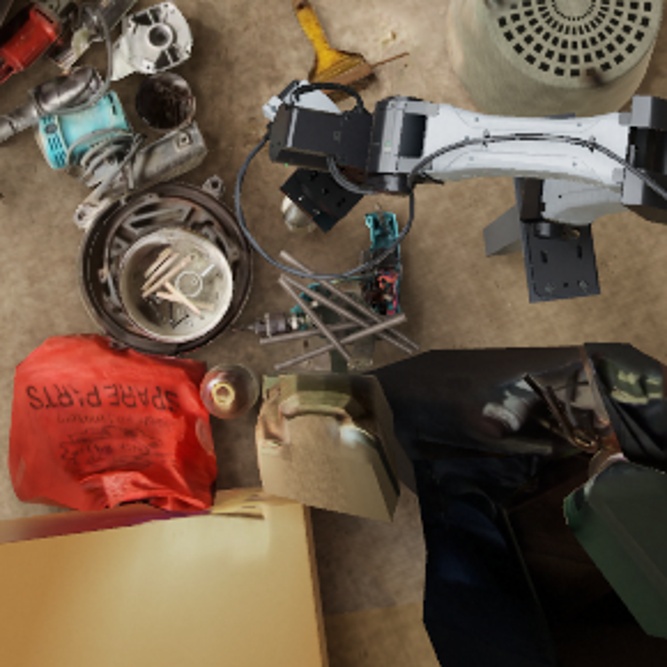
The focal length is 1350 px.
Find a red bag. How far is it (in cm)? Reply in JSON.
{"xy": [95, 403], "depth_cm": 188.9}
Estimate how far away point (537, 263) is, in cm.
151.9
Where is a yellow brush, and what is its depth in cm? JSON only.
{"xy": [339, 65], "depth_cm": 203.8}
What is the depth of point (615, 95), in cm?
195.0
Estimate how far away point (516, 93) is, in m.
1.93
